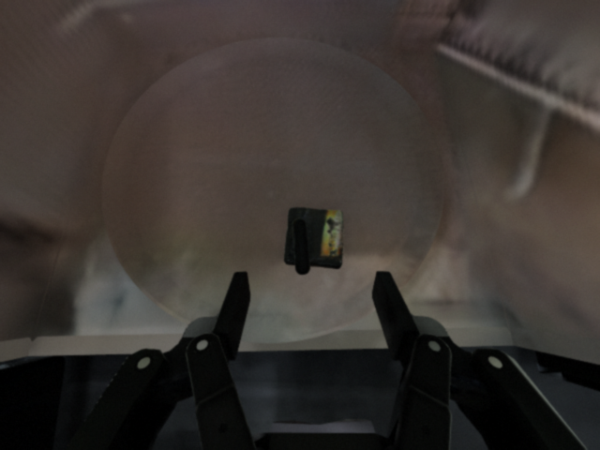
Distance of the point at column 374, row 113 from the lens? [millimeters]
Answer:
227mm
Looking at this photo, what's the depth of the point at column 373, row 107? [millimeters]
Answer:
229mm
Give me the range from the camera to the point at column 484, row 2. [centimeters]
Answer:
20.3cm
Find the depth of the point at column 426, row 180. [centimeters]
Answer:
20.3cm
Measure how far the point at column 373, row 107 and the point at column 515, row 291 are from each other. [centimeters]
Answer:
19.6cm
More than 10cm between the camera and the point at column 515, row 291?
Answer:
Yes
